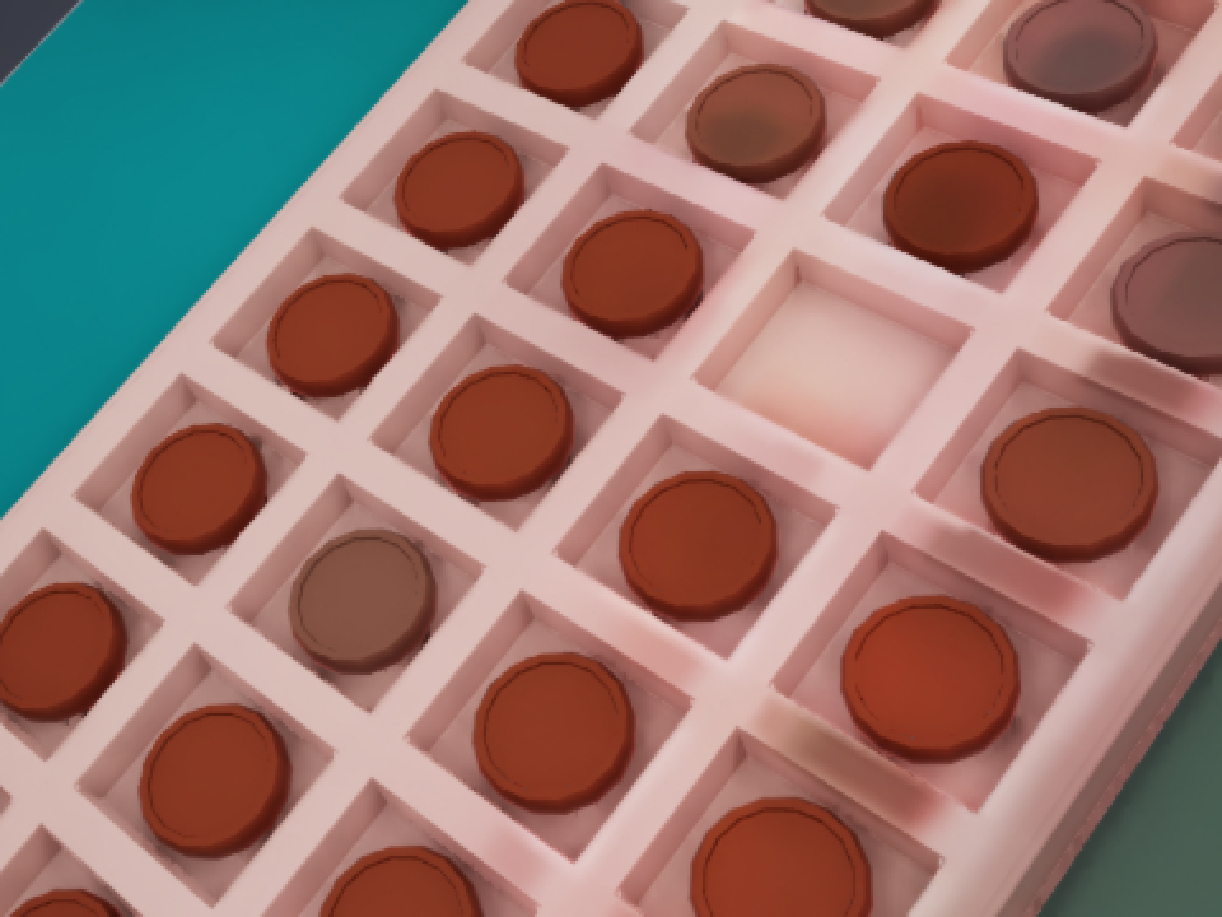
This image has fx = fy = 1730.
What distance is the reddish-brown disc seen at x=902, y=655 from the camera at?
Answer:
About 45.0 cm.
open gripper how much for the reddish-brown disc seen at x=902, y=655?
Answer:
About 4.5 cm.
